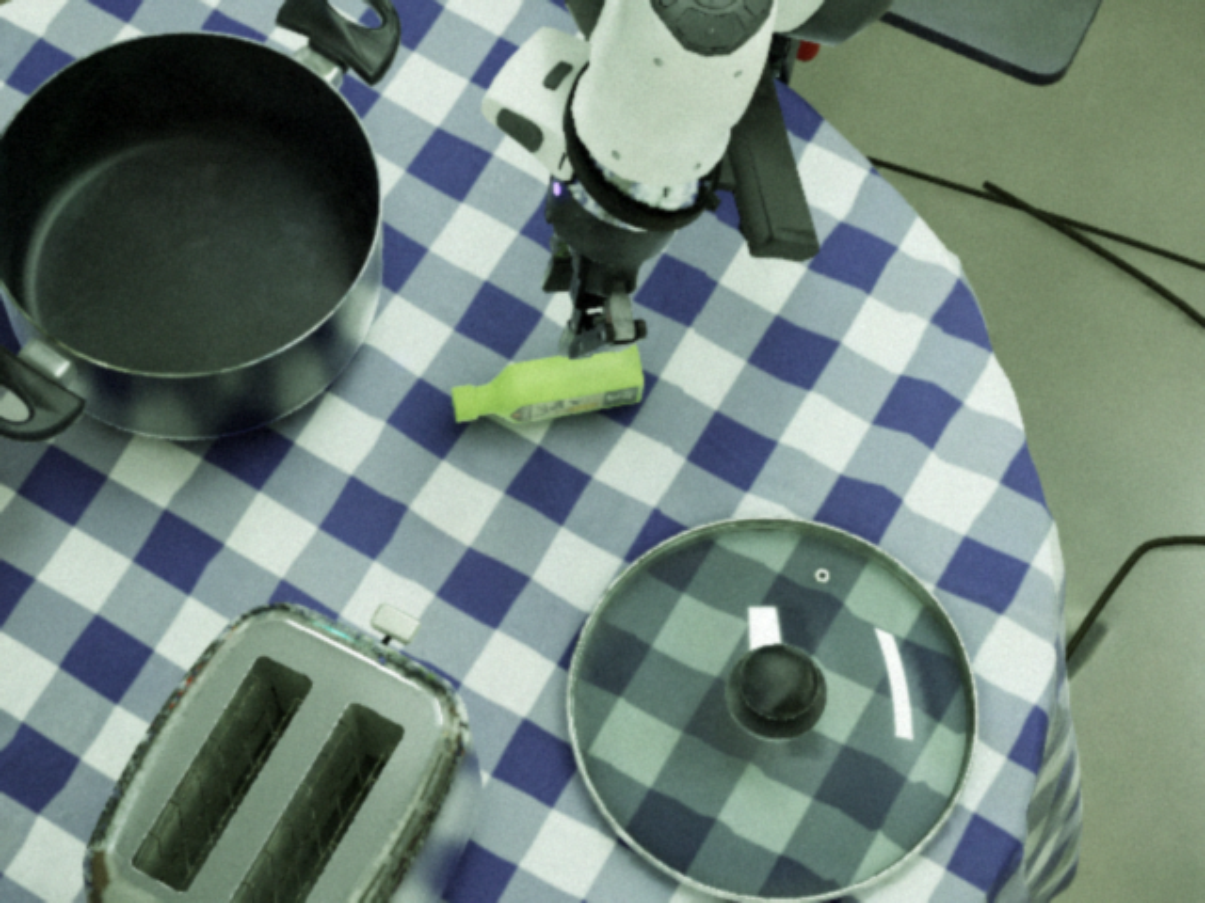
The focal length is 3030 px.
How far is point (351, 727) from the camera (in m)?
1.669
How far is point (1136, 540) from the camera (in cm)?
270.9
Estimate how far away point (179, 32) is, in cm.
189.6
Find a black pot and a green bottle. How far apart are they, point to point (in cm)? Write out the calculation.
Black pot: pixel (209, 273), depth ≈ 193.9 cm
Green bottle: pixel (537, 394), depth ≈ 187.2 cm
Offset across the image ≈ 22.5 cm
Depth offset = 193.9 - 187.2 = 6.7 cm
Total distance = √(offset across the image² + depth offset²) = √(22.5² + 6.7²) = 23.5 cm
